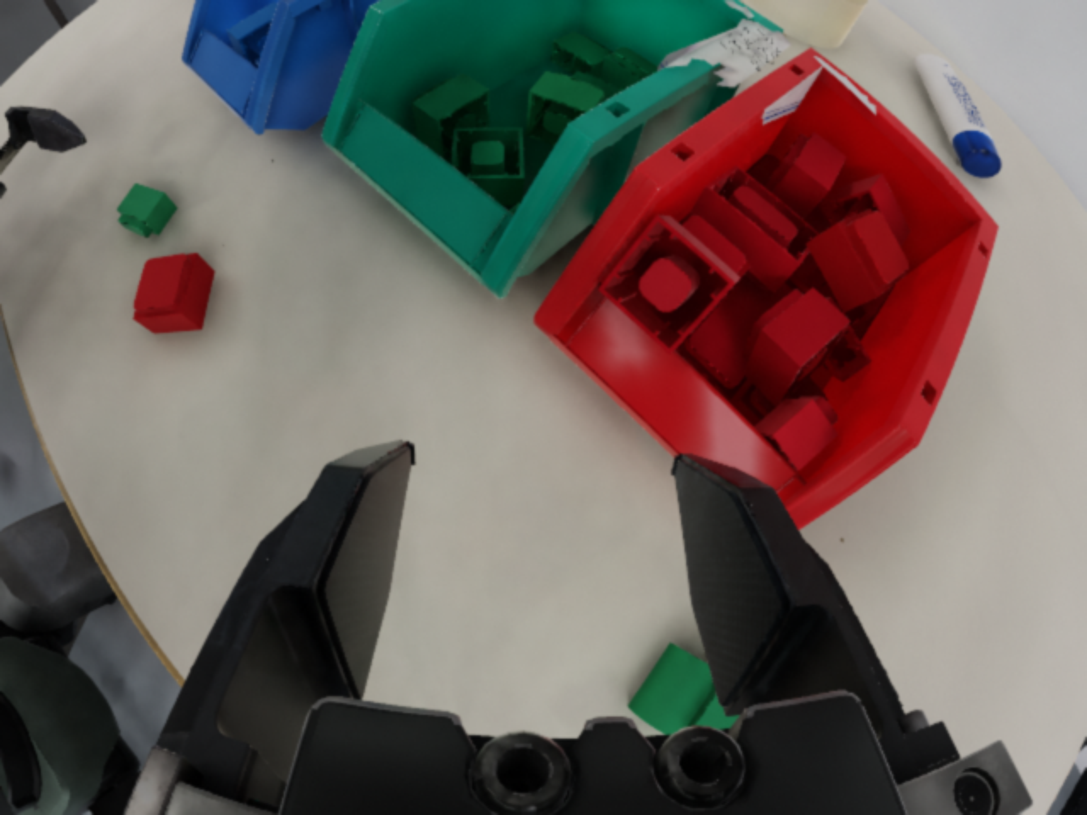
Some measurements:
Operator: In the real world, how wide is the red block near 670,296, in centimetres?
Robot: 3.0
